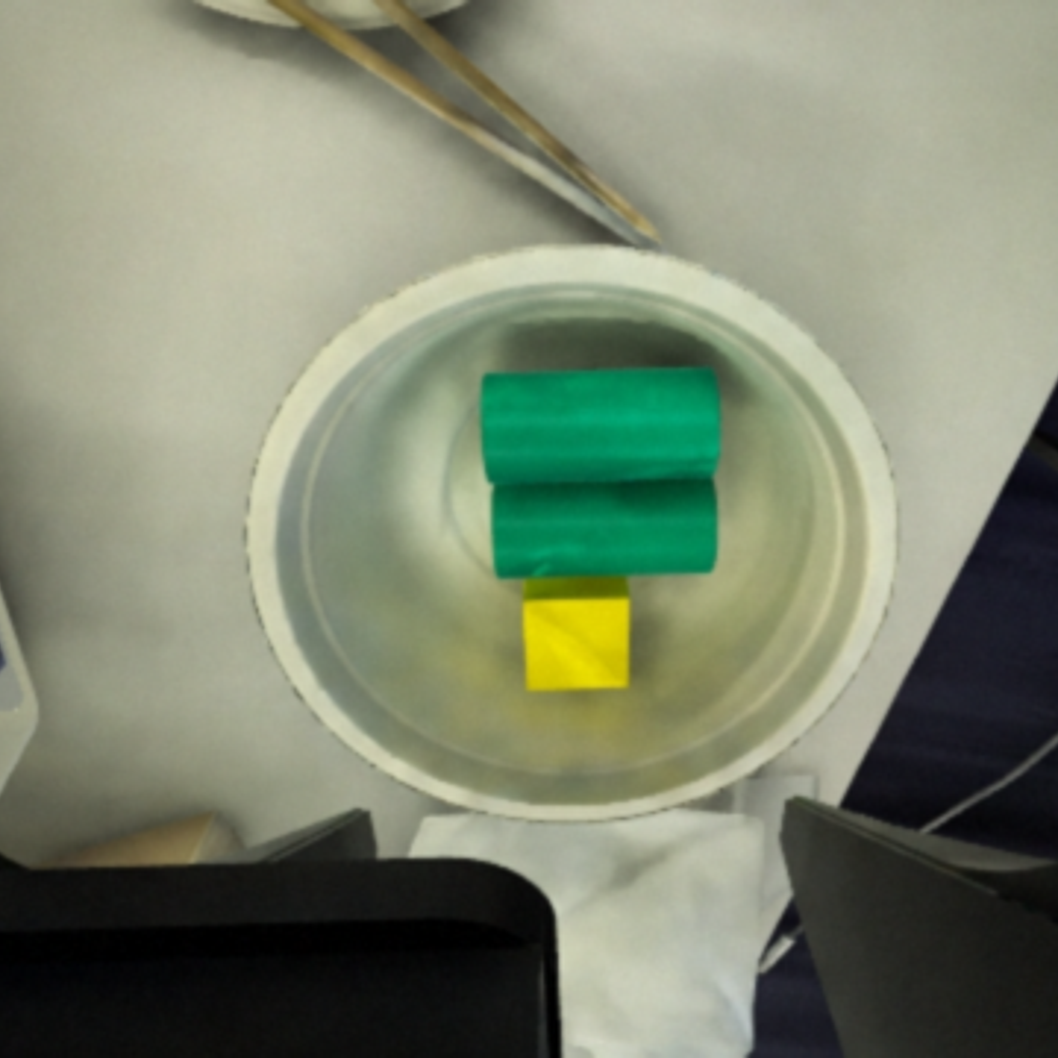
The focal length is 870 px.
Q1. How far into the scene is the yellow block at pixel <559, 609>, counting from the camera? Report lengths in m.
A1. 0.236 m.

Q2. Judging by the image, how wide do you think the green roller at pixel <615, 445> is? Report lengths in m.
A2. 0.028 m.

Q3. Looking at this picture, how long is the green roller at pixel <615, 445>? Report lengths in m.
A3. 0.059 m.

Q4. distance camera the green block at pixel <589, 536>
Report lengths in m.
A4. 0.228 m.

